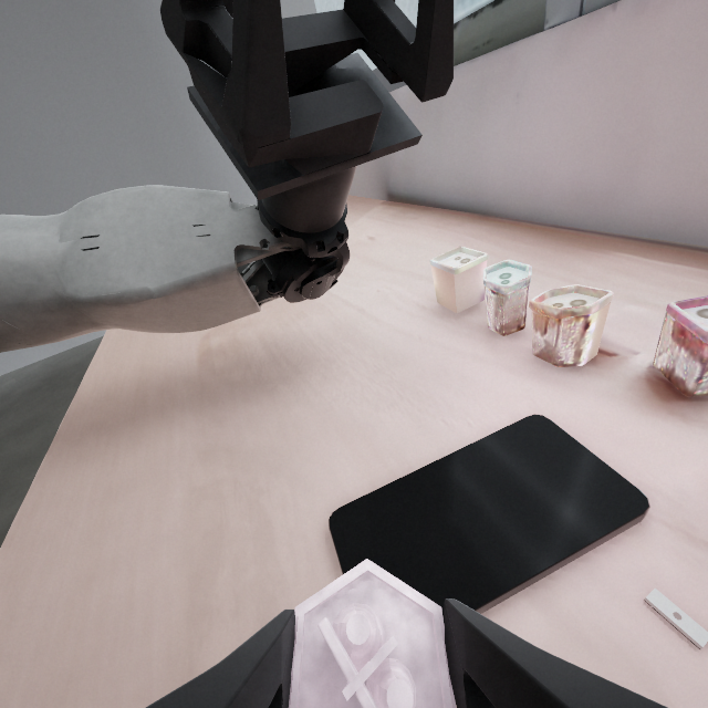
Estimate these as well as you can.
- range delta point <696, 362> minus the small metal blade at <665, 608>: 58 millimetres.
- camera depth of point <335, 649>: 67 millimetres.
- closer to camera (the cream tapered block at <458, 272> vs the pink glittery container at <685, 349>): The pink glittery container.
